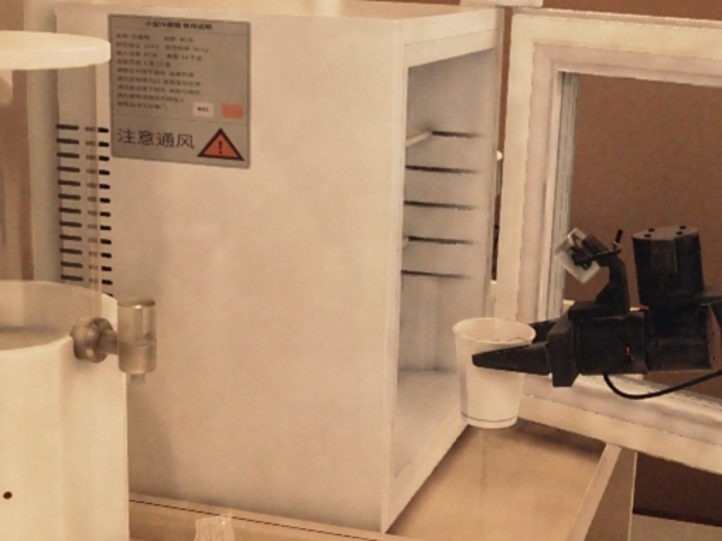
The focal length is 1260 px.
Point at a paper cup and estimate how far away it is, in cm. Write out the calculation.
Pixel: (496, 403)
Edge pixels: (493, 318), (493, 427)
Span in pixels = 427 − 318 = 109 px
Physical span ≈ 10.6 cm
Depth = focal length × physical span / span in pixels = 1260 × 10.6 / 109 = 122.5 cm
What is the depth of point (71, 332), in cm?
89.0
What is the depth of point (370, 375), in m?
1.066
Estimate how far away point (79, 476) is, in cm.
92.7
